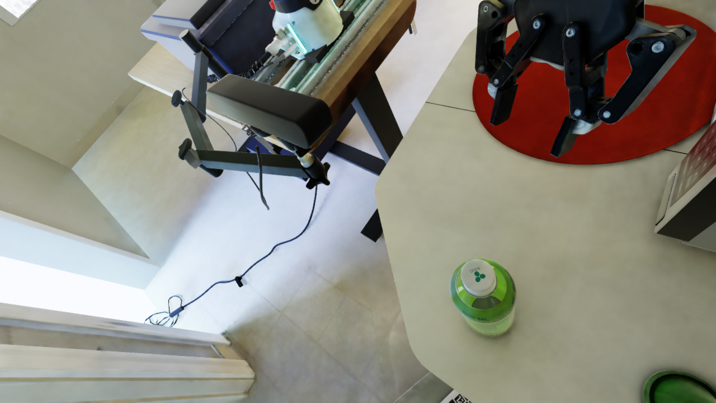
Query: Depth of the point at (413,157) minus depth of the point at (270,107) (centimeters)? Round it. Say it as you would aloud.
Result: Thirty-three centimetres.
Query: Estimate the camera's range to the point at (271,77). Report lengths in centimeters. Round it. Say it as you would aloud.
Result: Ninety-three centimetres.
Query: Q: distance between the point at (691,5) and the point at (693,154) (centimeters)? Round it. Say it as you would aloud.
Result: Forty centimetres.
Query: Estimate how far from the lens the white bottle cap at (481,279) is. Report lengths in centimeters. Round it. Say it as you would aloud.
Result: Twenty-eight centimetres.
